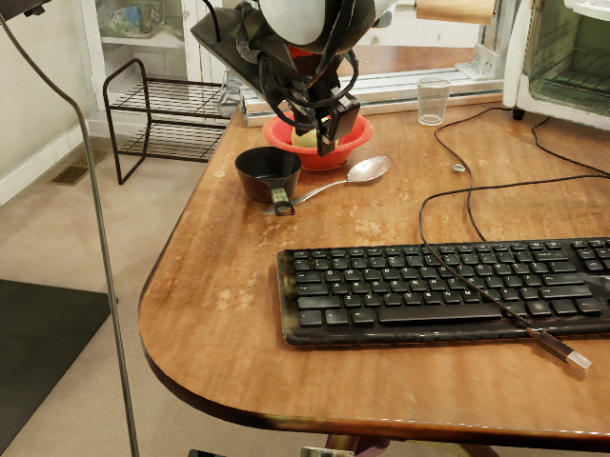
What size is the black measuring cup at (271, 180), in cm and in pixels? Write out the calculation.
Actual size ≈ 7.1 cm
Edges: (238, 176), (296, 183)
Apparent size = sqrt((296 - 238)^2 + (183 - 176)^2) = 58 px
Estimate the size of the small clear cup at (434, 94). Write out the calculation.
Actual size ≈ 7.7 cm
Edges: (434, 76), (434, 125)
Apparent size = 125 - 76 = 49 px
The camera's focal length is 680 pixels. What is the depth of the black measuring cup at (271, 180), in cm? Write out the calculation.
Depth = focal length * actual size / apparent size = 680 * 7.1 / 58 = 83.2 cm
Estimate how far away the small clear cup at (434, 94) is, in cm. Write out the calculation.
Depth = focal length * actual size / apparent size = 680 * 7.7 / 49 = 106.9 cm
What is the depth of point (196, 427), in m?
1.539
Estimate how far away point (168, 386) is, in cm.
59.4
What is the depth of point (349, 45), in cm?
51.4
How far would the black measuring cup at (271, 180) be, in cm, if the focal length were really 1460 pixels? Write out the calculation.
Depth = focal length * actual size / apparent size = 1460 * 7.1 / 58 = 178.7 cm
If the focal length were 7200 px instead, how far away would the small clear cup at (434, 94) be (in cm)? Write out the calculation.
Depth = focal length * actual size / apparent size = 7200 * 7.7 / 49 = 1131.4 cm
